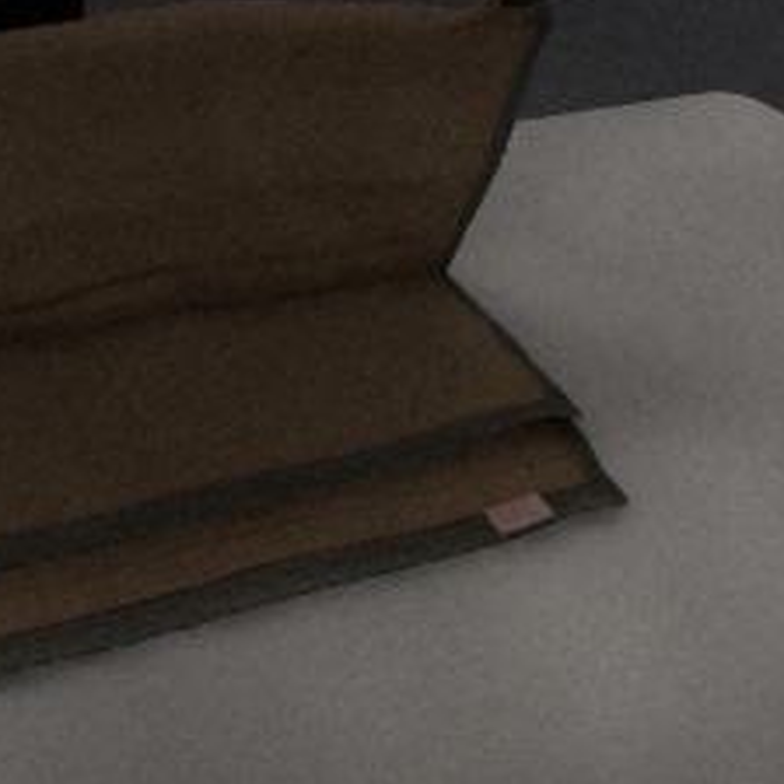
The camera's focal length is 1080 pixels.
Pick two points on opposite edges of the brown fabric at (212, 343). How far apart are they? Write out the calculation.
Actual size: about 25.1 cm
Edges: (147, 10), (264, 604)
Size in pixels = sqrt((264 - 147)^2 + (604 - 10)^2) = 605 px
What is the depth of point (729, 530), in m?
0.506
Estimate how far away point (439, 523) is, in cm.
48.9
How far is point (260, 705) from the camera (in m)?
0.407
